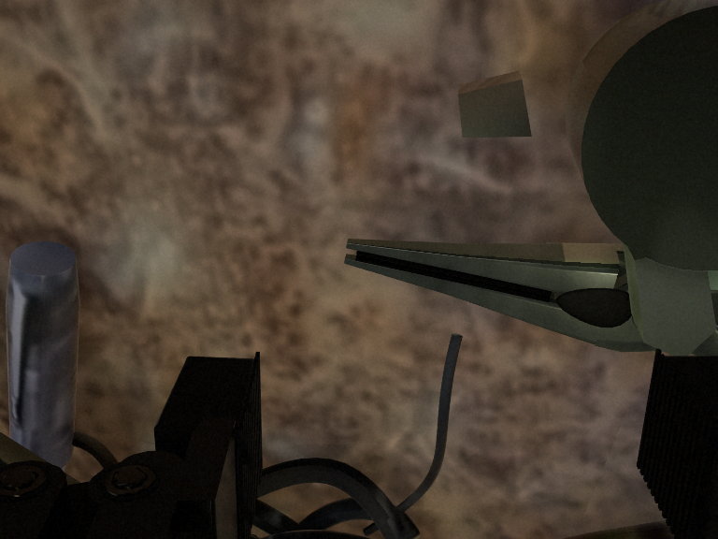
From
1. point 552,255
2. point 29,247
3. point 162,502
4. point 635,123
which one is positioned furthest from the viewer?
point 29,247

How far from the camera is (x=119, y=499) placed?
7.5 centimetres

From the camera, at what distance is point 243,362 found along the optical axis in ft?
0.328

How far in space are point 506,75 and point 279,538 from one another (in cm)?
11.6

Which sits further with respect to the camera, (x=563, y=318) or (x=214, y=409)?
(x=563, y=318)

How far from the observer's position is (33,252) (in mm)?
175

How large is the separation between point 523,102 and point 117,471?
78 millimetres

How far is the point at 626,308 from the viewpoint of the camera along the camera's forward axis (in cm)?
14.8

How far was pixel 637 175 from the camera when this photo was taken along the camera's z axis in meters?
0.120

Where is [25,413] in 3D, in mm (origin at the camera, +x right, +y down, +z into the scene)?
(-73, 31, 186)

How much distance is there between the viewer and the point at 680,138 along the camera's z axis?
0.117 metres

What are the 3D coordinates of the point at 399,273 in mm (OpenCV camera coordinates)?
(7, 1, 154)

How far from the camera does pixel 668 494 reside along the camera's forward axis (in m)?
0.098

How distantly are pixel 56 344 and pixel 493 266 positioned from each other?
0.093 meters

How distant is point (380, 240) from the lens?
0.154 metres

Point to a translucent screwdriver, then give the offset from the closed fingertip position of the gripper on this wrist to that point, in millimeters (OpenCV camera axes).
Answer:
[34,296], offset (-77, -12, 64)

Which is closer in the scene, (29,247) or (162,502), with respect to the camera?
(162,502)
